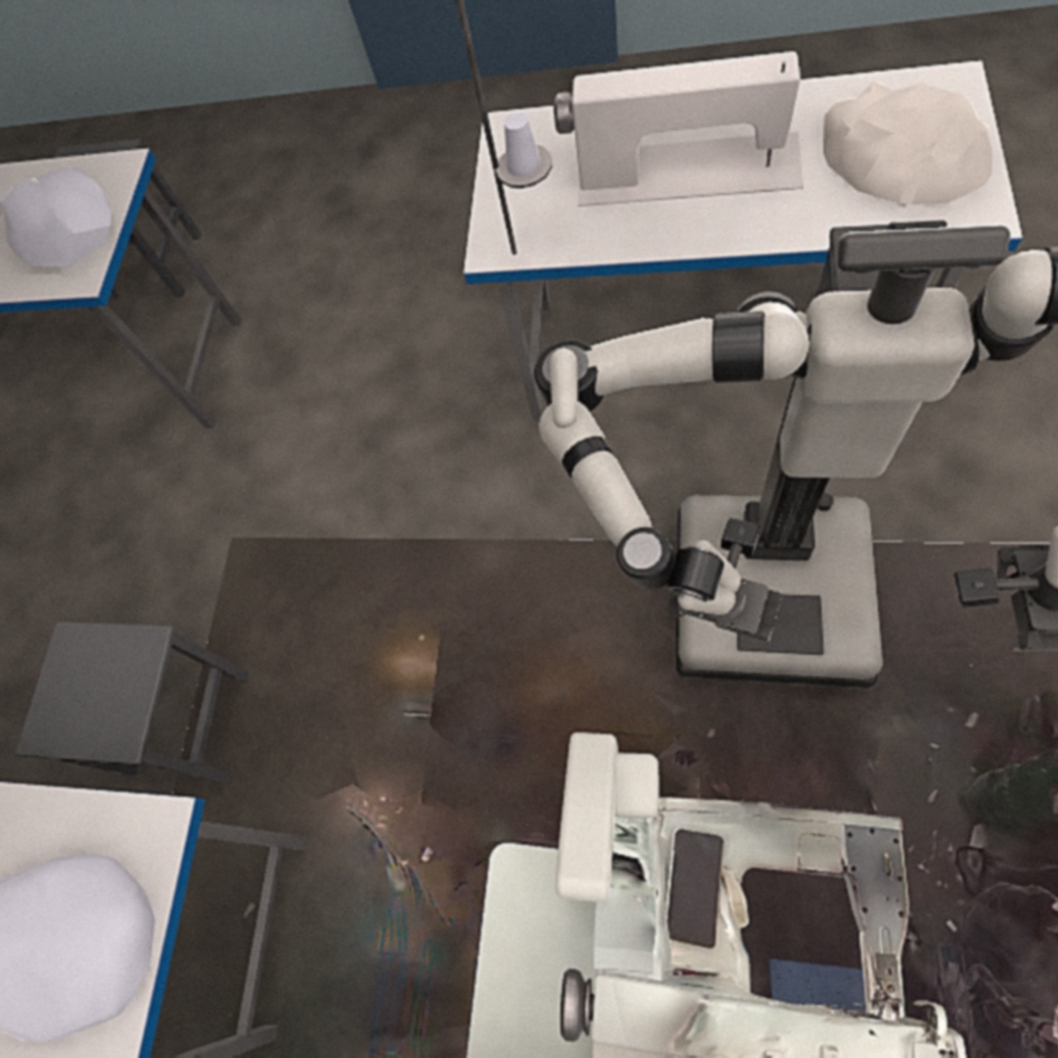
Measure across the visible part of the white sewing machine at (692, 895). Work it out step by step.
True size ~ 54.2 cm
Edges: (557, 895), (907, 895)
Size in the image = 907 - 557 = 350 px
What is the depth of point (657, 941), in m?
1.106
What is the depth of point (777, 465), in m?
1.693
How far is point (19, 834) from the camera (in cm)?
155.7
